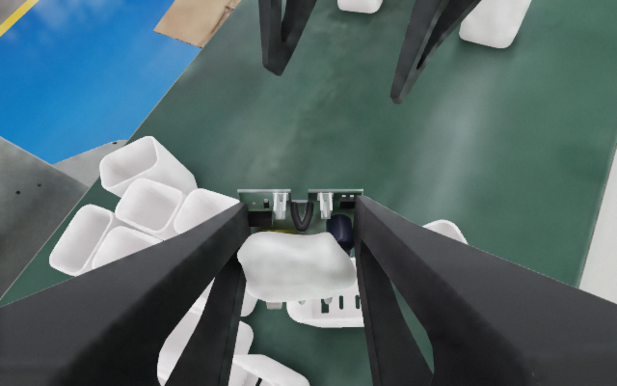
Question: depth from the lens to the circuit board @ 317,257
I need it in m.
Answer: 0.089

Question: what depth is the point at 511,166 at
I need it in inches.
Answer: 8.8

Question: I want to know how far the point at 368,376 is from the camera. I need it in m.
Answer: 0.189

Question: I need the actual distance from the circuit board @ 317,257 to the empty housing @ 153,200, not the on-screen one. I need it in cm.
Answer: 18.2

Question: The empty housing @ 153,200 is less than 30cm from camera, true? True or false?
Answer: True.

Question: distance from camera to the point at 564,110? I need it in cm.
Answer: 23.3

